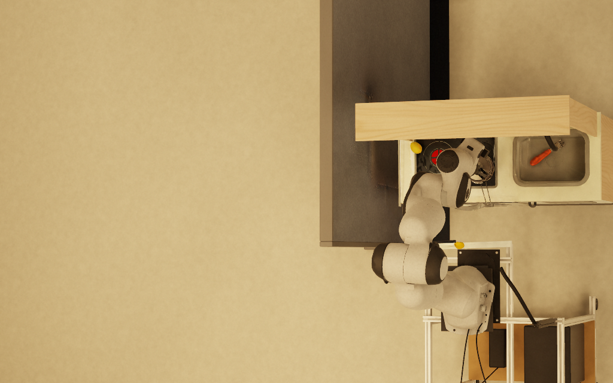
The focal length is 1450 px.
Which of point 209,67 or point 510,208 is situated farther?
point 209,67

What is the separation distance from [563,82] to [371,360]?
1.275m

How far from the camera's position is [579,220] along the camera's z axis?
5.276 m

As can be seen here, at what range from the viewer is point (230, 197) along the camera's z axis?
5.786 metres

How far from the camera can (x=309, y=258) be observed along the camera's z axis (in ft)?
18.546

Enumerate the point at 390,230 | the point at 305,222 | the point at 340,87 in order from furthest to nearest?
the point at 305,222 > the point at 390,230 > the point at 340,87

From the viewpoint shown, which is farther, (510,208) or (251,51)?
(251,51)

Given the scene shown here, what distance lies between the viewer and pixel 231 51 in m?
5.811

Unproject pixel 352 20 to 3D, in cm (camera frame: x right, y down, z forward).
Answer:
(15.5, -57.3, 484.5)

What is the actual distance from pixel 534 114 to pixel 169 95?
213.9 cm

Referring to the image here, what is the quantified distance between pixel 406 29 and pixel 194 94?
101.7 cm

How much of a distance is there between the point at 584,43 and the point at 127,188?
76.50 inches

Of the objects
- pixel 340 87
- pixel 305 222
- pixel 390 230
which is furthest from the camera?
pixel 305 222

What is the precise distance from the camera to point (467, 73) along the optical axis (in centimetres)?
545.2

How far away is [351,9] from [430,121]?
73.6 cm

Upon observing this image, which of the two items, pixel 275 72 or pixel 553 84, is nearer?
pixel 553 84

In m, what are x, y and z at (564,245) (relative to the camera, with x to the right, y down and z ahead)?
(0.941, 0.198, 5.293)

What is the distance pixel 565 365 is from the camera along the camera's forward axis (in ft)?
16.158

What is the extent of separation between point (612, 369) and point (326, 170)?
1.363 metres

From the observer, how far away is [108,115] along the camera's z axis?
19.699 feet

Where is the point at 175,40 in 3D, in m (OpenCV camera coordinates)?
(-0.533, -0.613, 5.905)

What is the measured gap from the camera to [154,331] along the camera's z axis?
5886 mm

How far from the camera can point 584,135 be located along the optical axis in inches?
180.96
